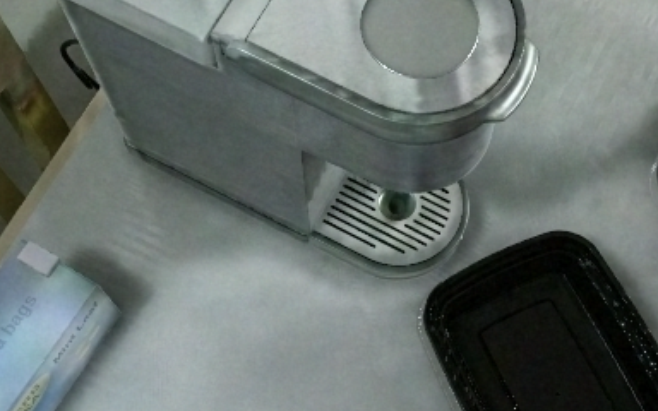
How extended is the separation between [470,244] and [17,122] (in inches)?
15.18

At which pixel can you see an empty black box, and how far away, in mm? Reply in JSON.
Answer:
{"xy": [520, 314], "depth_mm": 821}

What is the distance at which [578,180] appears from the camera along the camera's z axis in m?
0.87

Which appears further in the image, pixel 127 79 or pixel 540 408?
pixel 540 408

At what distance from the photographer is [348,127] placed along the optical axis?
598mm

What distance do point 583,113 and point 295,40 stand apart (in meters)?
0.39

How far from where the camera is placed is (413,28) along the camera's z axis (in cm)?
56.7

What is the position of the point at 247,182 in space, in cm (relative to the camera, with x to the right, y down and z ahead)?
(-5.8, -1.7, 78.5)

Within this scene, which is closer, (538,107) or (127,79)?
(127,79)

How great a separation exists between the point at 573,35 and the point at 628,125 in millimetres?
92

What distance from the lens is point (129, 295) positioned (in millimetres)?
842

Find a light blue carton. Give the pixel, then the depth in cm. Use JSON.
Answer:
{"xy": [48, 346], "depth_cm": 74.4}

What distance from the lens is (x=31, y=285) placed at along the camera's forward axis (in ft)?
2.49

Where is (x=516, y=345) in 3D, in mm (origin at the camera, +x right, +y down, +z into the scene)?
(141, 105, 813)

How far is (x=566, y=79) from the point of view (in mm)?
898

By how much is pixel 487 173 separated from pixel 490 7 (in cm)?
31.3

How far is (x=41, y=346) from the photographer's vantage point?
0.74 metres

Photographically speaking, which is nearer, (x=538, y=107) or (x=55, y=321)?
(x=55, y=321)

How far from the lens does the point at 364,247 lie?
816 millimetres
